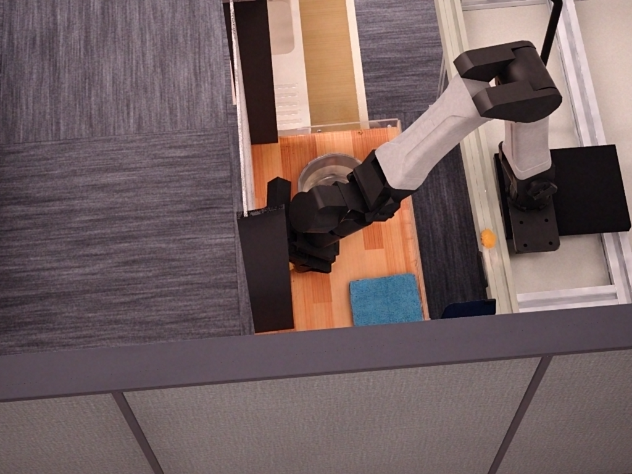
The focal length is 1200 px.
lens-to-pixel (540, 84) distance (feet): 5.1
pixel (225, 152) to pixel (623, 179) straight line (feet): 3.0
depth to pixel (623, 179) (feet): 6.6
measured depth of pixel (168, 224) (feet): 8.3
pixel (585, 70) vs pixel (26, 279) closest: pixel (585, 70)
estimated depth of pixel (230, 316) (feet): 8.0
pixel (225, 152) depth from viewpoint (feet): 8.5
